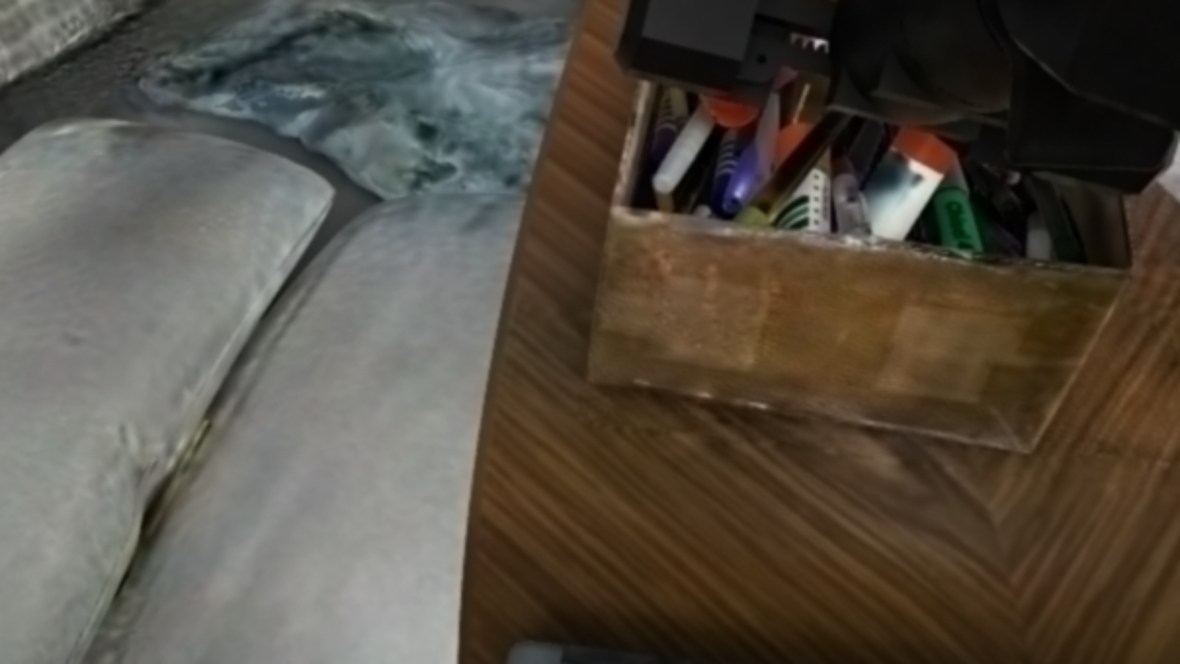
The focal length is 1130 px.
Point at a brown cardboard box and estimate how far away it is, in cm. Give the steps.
Pixel: (829, 319)
Opposite edges: (607, 230), (1097, 338)
Apparent size = sqrt((1097 - 607)**2 + (338 - 230)**2) = 502 px
Actual size ~ 19.3 cm
Distance from the camera = focal length * actual size / apparent size = 1130 * 19.3 / 502 = 43.4 cm
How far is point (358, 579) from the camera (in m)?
0.791
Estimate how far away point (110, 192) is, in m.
0.957
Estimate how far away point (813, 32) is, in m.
0.371
